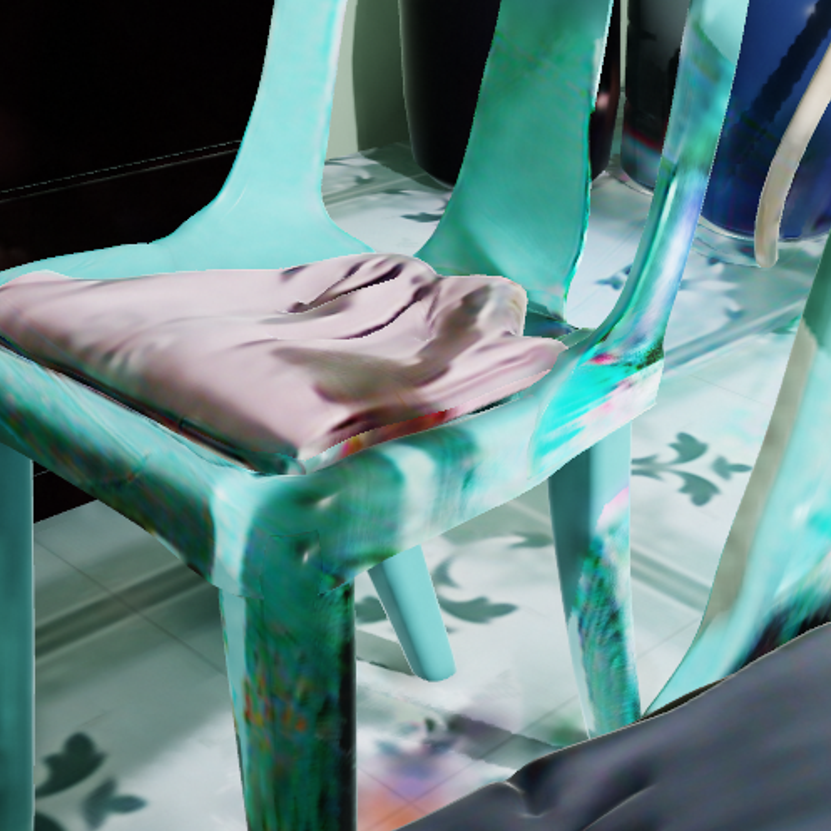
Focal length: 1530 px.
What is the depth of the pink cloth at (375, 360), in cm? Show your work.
True size ≈ 26.7 cm
Edges: (68, 377), (559, 351)
Size in pixels = √((559 − 68)² + (377 − 351)²) = 492 px
Depth = focal length × true size ÷ size in pixels = 1530 × 26.7 ÷ 492 = 83.0 cm
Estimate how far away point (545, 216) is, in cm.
104.4
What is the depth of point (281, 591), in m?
0.731
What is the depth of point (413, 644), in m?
1.284
